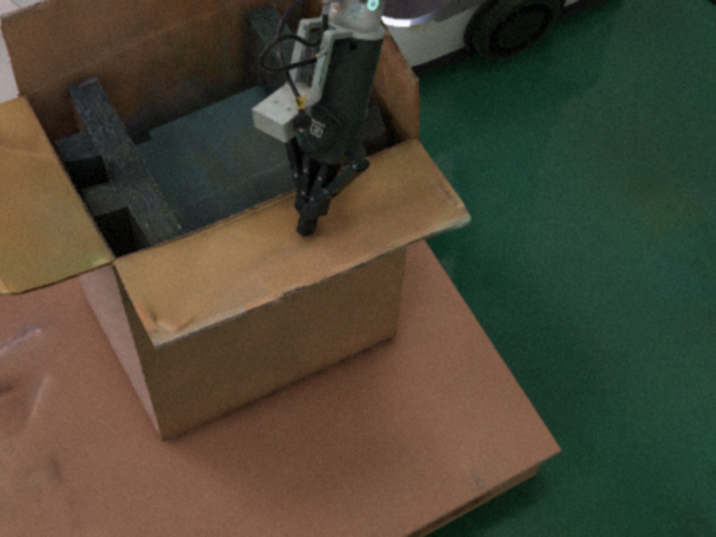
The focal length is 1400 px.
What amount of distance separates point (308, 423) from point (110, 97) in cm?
60.6

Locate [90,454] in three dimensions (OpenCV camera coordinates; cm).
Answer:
(-39.7, 27.6, 208.0)

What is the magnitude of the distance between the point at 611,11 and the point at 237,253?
1.31 metres

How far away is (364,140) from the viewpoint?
1688 mm

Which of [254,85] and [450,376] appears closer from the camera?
[254,85]

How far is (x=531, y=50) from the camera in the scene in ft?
8.51

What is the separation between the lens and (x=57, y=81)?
1701 millimetres

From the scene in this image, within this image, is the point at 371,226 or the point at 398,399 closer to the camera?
the point at 371,226

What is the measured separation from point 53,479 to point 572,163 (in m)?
1.06

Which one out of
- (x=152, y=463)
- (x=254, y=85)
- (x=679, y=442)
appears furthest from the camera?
(x=679, y=442)

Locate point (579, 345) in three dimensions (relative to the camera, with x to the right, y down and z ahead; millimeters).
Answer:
(369, 129, 2323)

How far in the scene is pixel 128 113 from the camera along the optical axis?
1.83m

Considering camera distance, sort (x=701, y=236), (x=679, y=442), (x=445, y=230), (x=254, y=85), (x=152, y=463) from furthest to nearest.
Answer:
(x=701, y=236) > (x=679, y=442) > (x=152, y=463) > (x=254, y=85) > (x=445, y=230)

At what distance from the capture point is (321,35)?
143.6 cm

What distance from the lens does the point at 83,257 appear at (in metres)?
1.57

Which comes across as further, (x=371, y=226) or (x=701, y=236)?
(x=701, y=236)

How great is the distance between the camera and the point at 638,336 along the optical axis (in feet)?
7.66

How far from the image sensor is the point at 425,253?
2.24 m

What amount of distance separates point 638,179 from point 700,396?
1.372 ft

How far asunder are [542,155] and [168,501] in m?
0.93

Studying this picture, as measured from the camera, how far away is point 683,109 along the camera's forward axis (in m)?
2.54

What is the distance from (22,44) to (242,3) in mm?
289

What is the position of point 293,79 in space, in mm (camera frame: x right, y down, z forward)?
(-68, -198, 1464)
